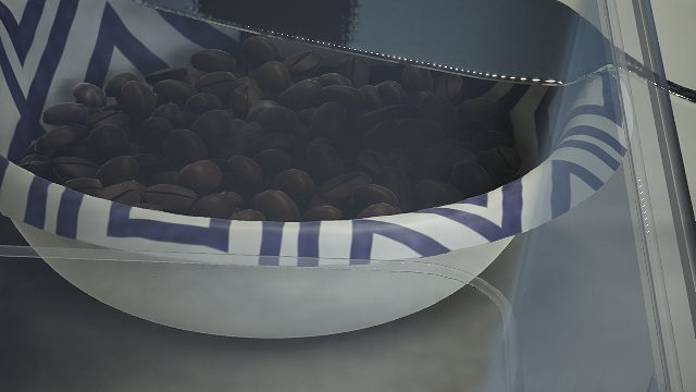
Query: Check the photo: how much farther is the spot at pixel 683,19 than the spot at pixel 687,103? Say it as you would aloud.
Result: One hundred five millimetres.
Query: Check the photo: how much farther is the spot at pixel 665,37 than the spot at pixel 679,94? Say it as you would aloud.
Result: Ninety-five millimetres.
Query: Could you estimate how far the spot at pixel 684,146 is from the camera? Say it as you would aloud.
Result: Five hundred sixty millimetres.
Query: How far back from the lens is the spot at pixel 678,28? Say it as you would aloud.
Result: Six hundred seventeen millimetres.
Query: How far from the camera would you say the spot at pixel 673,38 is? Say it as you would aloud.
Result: Six hundred twelve millimetres.
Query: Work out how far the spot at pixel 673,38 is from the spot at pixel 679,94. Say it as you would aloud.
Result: Ninety-seven millimetres.
